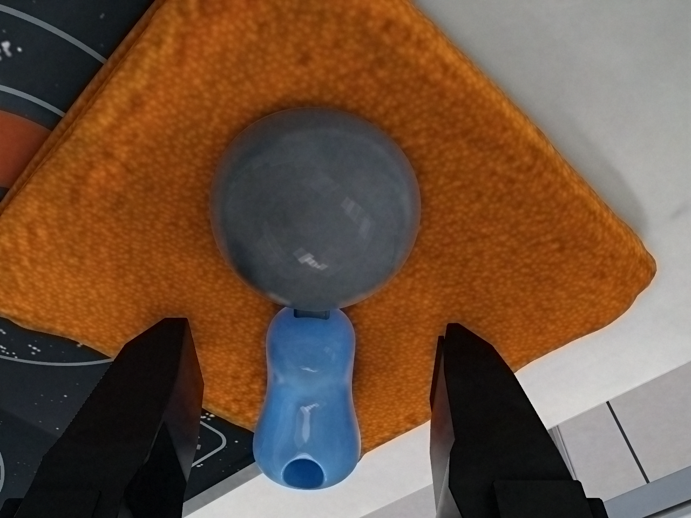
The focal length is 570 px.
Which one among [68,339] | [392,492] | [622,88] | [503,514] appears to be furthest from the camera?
[392,492]

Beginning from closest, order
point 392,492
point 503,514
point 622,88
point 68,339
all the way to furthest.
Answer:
1. point 503,514
2. point 622,88
3. point 68,339
4. point 392,492

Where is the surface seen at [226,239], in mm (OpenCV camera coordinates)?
(-19, -3, 88)

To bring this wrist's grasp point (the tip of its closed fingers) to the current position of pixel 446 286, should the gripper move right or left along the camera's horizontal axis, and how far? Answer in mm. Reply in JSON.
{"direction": "right", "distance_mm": 27}

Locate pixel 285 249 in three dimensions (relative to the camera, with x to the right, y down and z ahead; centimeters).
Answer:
(-0.9, -0.1, 8.3)

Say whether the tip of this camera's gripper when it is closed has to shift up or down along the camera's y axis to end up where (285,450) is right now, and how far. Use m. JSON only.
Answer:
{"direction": "down", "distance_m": 0.020}

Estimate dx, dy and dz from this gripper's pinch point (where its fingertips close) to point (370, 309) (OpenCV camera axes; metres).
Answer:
(0.012, -0.010, 0.000)

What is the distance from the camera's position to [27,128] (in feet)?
0.352

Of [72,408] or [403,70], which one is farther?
[72,408]

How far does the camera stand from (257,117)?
94 mm

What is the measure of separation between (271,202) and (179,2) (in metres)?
0.033

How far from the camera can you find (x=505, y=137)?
9.5cm

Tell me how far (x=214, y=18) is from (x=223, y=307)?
60 millimetres

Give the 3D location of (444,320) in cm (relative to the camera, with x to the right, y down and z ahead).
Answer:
(2.1, 1.3, 12.2)

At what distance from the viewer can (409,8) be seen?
0.085 meters

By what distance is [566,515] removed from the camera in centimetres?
7.8

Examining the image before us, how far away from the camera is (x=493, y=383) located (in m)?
0.099

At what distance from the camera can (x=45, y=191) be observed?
106 mm

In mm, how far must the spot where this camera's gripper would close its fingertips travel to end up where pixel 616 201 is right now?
73

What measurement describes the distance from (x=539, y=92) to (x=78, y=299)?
0.339 ft

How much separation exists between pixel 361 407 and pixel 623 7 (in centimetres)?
10.2

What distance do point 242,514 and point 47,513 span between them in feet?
0.419

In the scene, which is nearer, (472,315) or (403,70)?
(403,70)

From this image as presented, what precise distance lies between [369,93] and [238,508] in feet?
0.522

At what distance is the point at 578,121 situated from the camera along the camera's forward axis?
11.1 centimetres

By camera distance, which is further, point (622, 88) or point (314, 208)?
point (622, 88)

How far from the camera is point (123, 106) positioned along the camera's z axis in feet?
0.309
